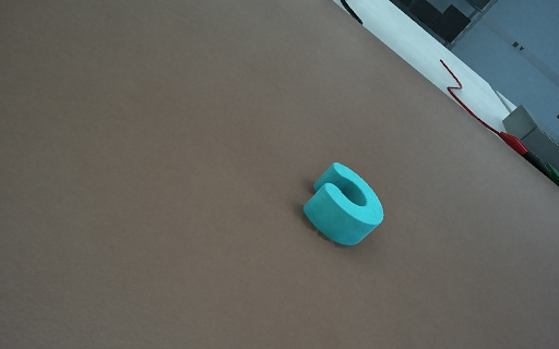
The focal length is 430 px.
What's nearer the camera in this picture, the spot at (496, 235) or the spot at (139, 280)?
The spot at (139, 280).
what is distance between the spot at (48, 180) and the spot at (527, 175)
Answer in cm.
42.5 cm.
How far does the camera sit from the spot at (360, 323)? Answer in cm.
10.7 cm.
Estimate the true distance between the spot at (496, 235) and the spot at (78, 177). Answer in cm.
20.5 cm.
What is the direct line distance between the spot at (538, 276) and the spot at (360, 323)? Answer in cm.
15.4 cm.
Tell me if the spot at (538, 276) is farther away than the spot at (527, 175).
No.
